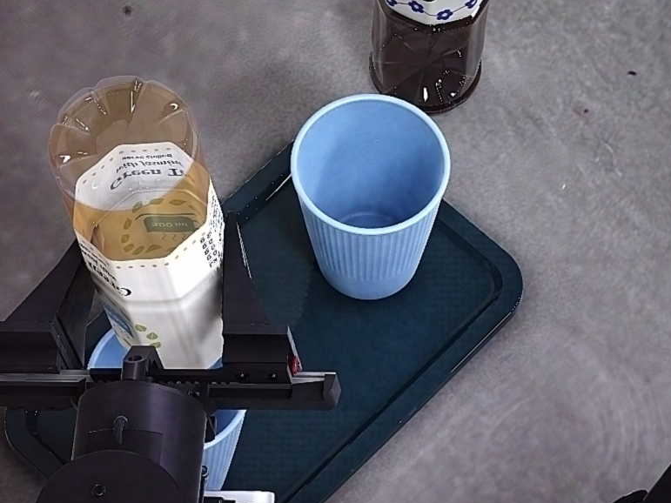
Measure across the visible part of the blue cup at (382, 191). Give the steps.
True size ≈ 7.9 cm
Edges: (303, 215), (449, 172)
Apparent size = √((449 − 303)² + (215 − 172)²) = 152 px
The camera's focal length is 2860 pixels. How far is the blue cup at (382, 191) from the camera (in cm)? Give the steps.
Distance = focal length × true size / apparent size = 2860 × 7.9 / 152 = 148.6 cm
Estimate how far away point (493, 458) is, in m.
1.534
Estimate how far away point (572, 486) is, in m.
1.529
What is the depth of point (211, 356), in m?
1.331
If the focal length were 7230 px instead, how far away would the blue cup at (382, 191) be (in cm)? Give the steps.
Distance = focal length × true size / apparent size = 7230 × 7.9 / 152 = 375.8 cm
